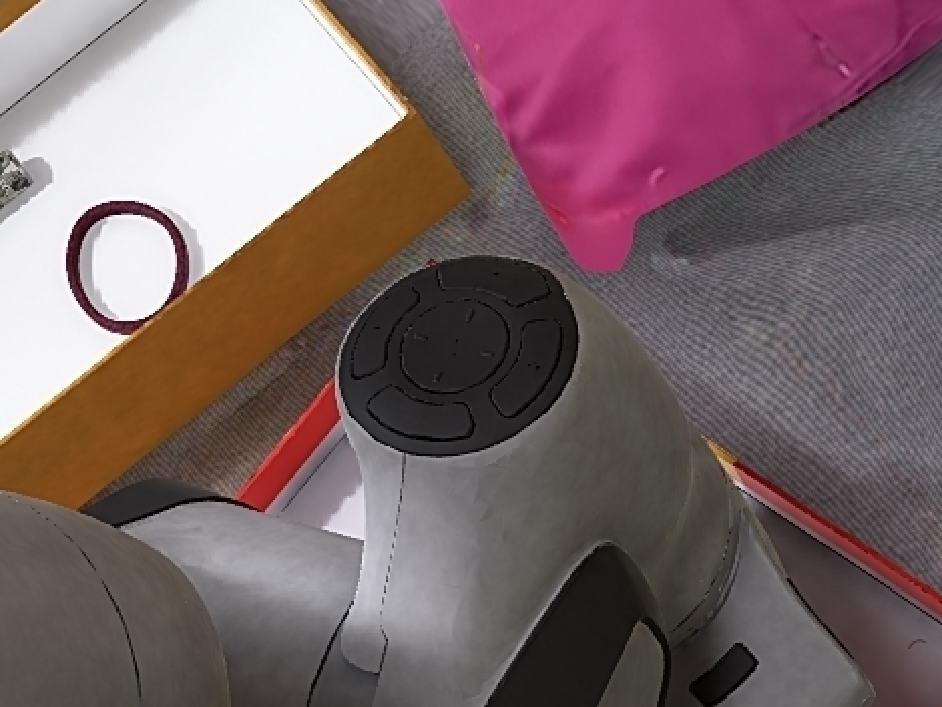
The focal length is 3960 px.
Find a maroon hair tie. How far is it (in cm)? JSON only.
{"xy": [95, 211], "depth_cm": 154.0}
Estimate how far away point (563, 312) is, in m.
1.103
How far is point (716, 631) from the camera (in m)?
1.187
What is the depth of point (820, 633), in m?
1.181
